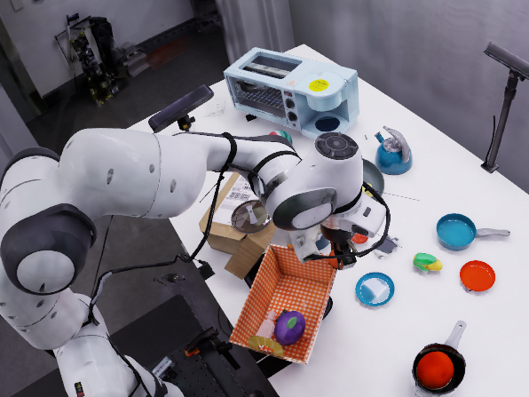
how far away is the small blue plate located at (377,286) from the camera in this shot
[cm] -> Around 108.7 centimetres.
With the gripper opened to 5.2 centimetres, will the small blue plate located at (377,286) fit between the fingers? True or false? -> false
Is it the blue kettle located at (398,159) or the glass lid located at (245,214) that's closer to the camera? -> The glass lid, by the look of it.
If I'm looking through this camera, how far away is the red plate located at (473,275), in cm? -> Somewhere near 107.3 centimetres.
